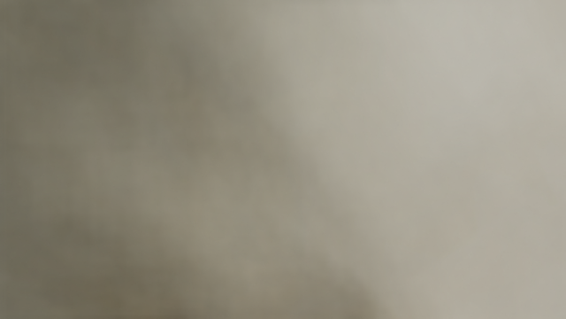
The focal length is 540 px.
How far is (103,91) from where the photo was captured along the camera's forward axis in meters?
0.084

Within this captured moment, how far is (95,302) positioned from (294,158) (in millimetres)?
42

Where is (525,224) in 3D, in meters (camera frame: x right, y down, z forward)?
(0.044, 0.012, 0.098)

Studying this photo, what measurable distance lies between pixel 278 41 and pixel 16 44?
3.9 cm

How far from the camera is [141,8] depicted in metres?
0.081

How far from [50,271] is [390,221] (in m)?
0.058

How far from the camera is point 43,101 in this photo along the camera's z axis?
8.3 centimetres

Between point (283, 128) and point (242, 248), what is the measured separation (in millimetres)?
22

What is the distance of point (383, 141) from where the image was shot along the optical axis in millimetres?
91

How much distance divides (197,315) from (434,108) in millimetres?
55

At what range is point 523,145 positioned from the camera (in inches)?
3.69

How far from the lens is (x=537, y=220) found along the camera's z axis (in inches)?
3.86

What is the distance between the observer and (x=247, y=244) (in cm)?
9.3

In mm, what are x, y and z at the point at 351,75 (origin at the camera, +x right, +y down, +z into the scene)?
(11, -13, 87)

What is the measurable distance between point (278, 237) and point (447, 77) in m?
0.039

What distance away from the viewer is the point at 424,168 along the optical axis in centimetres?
9.3

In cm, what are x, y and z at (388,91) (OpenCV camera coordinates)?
(1.7, -1.1, 8.9)

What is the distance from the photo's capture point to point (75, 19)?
0.264ft
